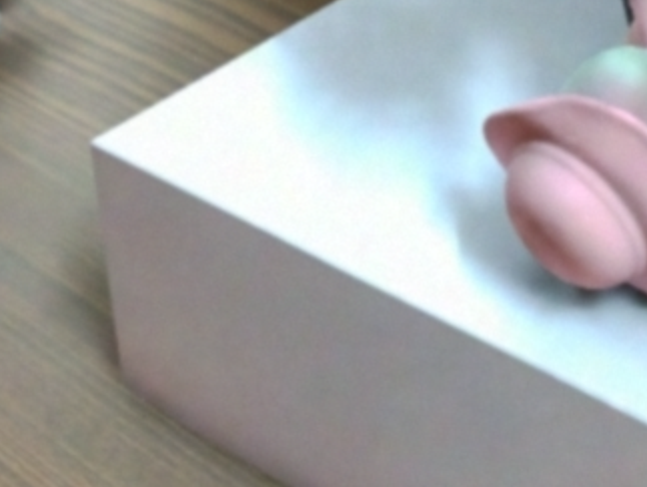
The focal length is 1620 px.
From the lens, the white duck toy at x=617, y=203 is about 0.364 m away.
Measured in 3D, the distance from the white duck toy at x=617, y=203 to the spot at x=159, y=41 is 0.359 m.
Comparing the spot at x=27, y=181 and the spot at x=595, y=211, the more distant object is the spot at x=27, y=181.
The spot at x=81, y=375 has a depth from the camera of 0.521 m.
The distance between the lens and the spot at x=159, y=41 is 0.689 m.
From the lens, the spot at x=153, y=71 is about 0.670 m away.
